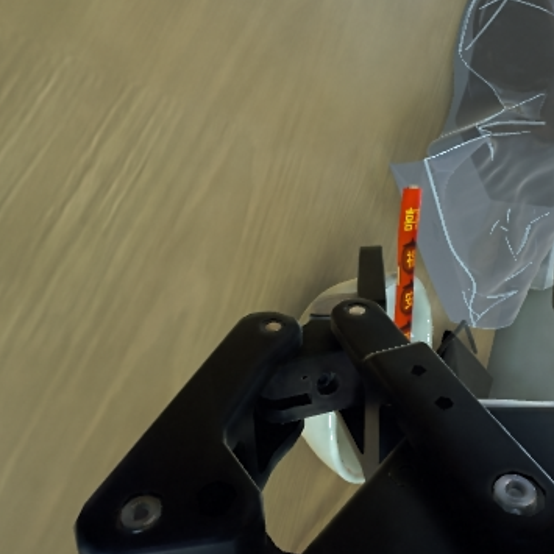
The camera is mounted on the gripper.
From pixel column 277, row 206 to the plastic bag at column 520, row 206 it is 27.0 centimetres.
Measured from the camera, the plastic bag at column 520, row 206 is 47.5 centimetres away.
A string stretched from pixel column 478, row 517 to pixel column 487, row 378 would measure 69.4 centimetres.
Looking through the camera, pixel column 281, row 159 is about 32.4 centimetres away.
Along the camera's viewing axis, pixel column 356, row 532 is 7.6 centimetres out.
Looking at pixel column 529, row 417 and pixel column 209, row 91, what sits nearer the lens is pixel column 529, row 417.
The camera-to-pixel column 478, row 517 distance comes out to 6.9 centimetres.
